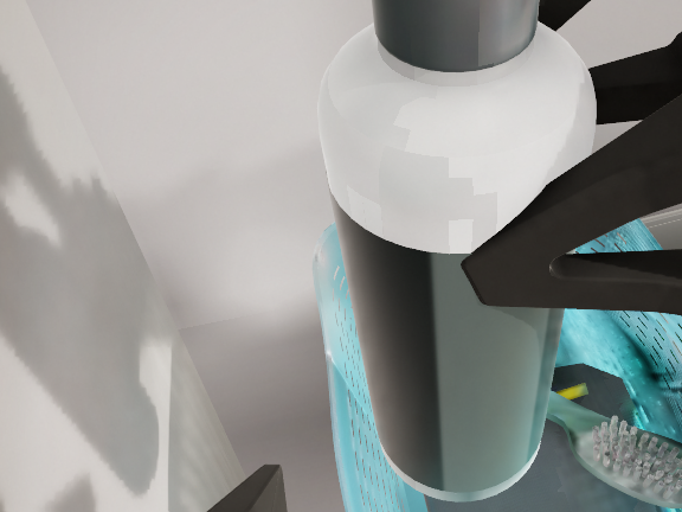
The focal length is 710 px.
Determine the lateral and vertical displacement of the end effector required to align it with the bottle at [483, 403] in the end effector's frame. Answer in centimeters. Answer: right by 0.1; down by 1.1
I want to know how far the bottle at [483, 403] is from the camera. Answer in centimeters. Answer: 16.0
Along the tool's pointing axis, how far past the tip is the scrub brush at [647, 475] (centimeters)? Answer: 19.1
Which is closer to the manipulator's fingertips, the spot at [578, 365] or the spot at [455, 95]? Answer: spot at [455, 95]
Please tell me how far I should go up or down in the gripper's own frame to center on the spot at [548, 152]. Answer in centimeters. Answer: up by 5.4
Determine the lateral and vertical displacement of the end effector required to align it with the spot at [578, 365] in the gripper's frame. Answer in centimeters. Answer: right by 7.1; down by 14.8
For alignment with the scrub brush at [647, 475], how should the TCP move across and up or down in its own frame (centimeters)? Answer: right by 9.5; down by 16.7
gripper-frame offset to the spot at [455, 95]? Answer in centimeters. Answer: left by 0.7; up by 6.3; forward by 1.7
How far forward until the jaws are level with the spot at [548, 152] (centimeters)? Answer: 1.6
